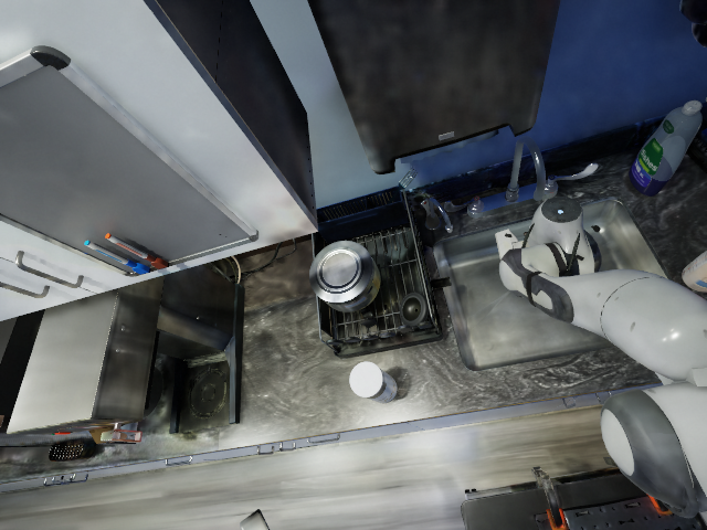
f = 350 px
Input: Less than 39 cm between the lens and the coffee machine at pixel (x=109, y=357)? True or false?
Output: false
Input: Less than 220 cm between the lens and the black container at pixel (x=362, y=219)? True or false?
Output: true
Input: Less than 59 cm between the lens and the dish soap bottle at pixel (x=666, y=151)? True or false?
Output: false
